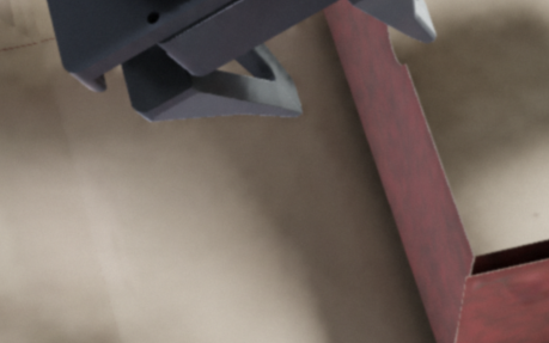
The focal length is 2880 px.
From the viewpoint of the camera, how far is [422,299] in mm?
975

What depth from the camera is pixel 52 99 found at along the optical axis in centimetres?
103.4

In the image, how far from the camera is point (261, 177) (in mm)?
1013

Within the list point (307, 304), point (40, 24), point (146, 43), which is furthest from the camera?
point (40, 24)

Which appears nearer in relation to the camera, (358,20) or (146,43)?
(146,43)

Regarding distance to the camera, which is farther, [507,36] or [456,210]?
[507,36]

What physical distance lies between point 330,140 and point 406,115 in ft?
0.23

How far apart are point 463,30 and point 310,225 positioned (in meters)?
0.10

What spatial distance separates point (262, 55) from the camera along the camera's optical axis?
890mm

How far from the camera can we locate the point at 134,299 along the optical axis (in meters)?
0.98

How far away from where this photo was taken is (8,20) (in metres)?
1.06

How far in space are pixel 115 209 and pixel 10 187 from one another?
0.126 feet

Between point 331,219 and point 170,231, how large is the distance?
56 millimetres

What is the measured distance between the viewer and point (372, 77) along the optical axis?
99.3 centimetres

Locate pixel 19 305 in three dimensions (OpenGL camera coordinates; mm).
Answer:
(-87, -46, -982)

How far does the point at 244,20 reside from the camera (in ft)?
2.66

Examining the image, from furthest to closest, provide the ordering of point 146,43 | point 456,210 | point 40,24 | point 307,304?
point 40,24 → point 307,304 → point 456,210 → point 146,43

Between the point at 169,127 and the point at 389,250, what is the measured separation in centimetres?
9.4

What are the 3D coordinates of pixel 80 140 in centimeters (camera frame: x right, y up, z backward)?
(-6.9, 1.1, -102.3)

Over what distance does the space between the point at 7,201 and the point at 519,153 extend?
180 millimetres

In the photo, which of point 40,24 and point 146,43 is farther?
point 40,24

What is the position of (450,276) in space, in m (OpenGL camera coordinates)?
(0.057, -0.034, -0.935)

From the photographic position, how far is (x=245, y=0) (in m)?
0.81
